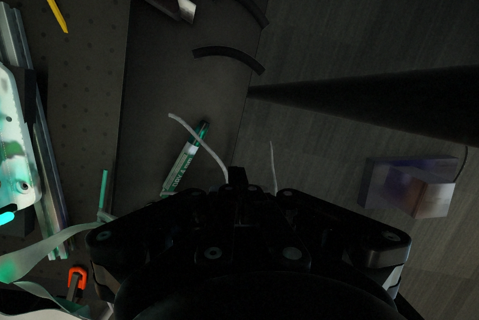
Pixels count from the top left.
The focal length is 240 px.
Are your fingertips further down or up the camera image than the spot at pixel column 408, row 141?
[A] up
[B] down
B
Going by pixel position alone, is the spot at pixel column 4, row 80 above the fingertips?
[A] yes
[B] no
A
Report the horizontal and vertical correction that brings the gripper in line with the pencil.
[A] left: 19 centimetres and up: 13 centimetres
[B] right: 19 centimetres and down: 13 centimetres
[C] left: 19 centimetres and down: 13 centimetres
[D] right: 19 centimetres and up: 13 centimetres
A
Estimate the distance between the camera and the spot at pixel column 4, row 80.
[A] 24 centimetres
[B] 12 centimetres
A
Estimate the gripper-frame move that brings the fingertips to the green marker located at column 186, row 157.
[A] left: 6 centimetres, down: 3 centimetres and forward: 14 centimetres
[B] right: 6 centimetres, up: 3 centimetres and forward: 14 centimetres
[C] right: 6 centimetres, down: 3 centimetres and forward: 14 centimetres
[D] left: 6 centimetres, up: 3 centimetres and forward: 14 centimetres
A
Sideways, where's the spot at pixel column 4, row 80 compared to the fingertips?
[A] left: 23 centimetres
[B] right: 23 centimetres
A
